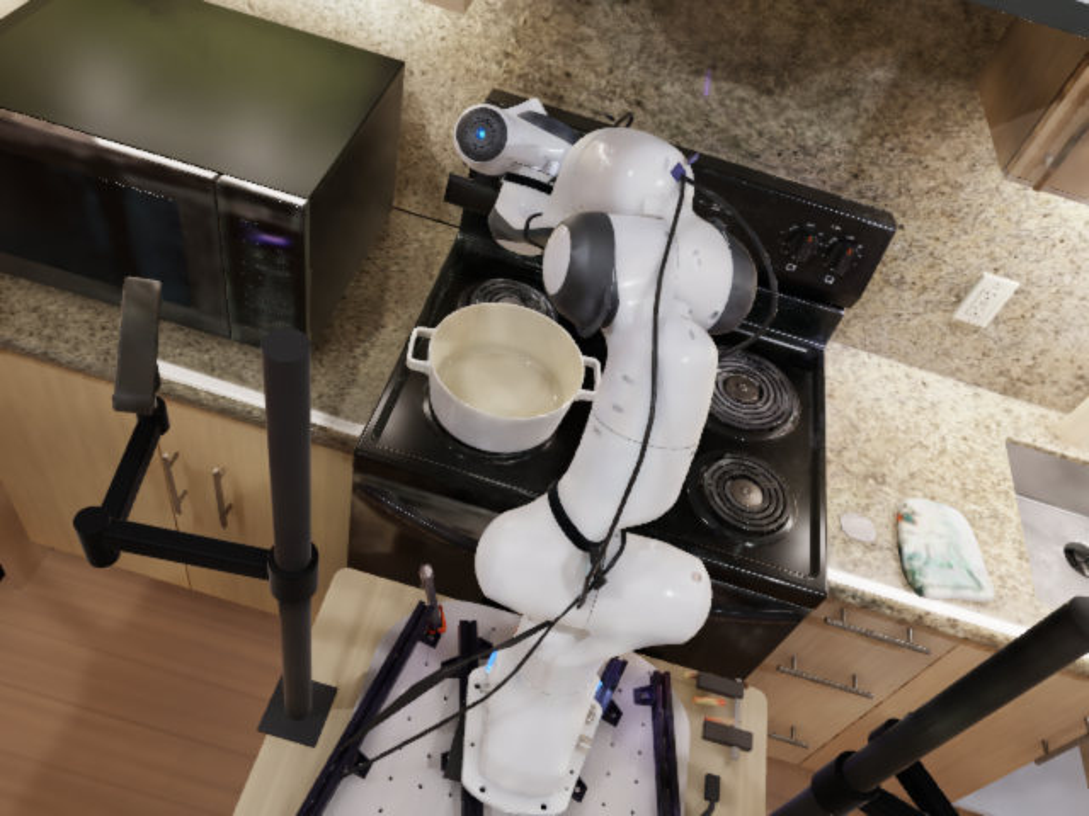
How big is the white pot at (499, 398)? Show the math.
Real size ≈ 25.3 cm
Edges: (453, 312), (552, 432)
Apparent size = √((552 − 453)² + (432 − 312)²) = 156 px
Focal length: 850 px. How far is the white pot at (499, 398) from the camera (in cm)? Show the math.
Distance from the camera = focal length × real size / apparent size = 850 × 25.3 / 156 = 137.9 cm
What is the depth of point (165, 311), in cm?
141.3
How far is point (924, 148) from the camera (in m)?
1.450
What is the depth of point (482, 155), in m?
1.098
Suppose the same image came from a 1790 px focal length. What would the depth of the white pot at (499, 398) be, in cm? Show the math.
Distance from the camera = focal length × real size / apparent size = 1790 × 25.3 / 156 = 290.3 cm
